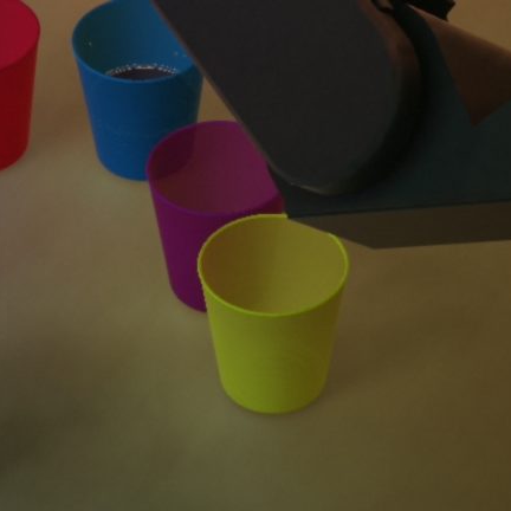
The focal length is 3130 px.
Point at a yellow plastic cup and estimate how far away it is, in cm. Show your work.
Pixel: (262, 284)
Edges: (204, 299), (335, 326)
Size in the image = √((335 − 204)² + (326 − 299)²) = 134 px
Actual size ≈ 6.9 cm
Depth = focal length × actual size ÷ size in the image = 3130 × 6.9 ÷ 134 = 161.2 cm
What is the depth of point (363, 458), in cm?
159.7
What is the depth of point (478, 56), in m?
1.337
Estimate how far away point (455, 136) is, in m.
1.296
